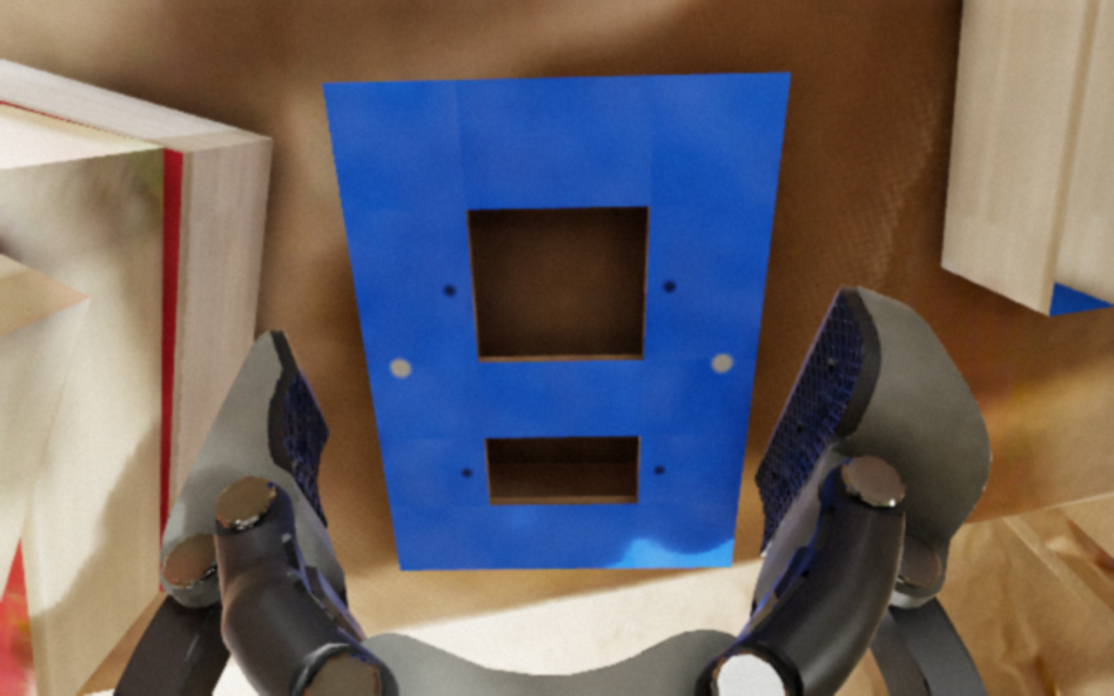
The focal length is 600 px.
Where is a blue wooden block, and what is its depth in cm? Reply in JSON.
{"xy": [634, 343], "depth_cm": 16.1}
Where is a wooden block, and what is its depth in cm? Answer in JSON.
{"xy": [998, 247], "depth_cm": 13.3}
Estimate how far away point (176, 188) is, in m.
0.112
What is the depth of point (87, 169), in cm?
9.2
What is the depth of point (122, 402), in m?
0.116
